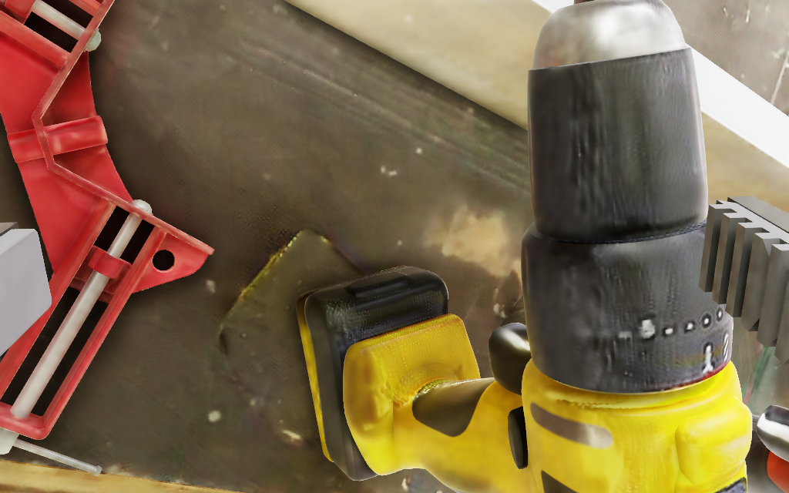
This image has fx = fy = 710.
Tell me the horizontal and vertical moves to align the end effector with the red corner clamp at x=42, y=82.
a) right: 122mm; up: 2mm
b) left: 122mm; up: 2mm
b) left: 122mm; up: 2mm
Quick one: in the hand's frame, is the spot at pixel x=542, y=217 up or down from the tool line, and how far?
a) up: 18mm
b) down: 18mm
b) down: 18mm
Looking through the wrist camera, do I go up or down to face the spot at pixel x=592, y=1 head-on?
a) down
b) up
b) up
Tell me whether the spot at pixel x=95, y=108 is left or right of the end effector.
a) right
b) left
b) left
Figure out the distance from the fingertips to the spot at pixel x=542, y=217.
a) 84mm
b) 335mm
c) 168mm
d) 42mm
a) 84mm
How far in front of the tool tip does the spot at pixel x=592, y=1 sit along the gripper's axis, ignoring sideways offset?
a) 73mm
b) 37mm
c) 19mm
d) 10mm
a) 73mm
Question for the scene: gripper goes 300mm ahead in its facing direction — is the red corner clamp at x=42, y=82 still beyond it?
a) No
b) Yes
a) No
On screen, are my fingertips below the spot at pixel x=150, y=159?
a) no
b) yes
b) yes
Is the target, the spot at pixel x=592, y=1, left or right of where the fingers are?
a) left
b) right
b) right
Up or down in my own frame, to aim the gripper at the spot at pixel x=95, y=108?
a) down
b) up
a) down
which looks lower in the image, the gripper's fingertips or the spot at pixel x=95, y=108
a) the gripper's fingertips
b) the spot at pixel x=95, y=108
a) the gripper's fingertips
